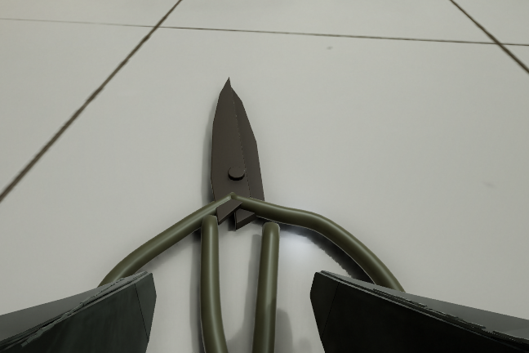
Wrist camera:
If you want to line up with pixel (x=351, y=250), is it a left or a right move?
1: left 2: right
Answer:
2: right
By how much should the gripper move forward to bring its tips level with the scissors located at (x=241, y=189)?
1: 8.6 cm 2: 5.0 cm
Answer:
2: 5.0 cm
If the gripper were to line up with pixel (x=455, y=205), would it shift left or right?
1: right 2: left
Answer:
1: right
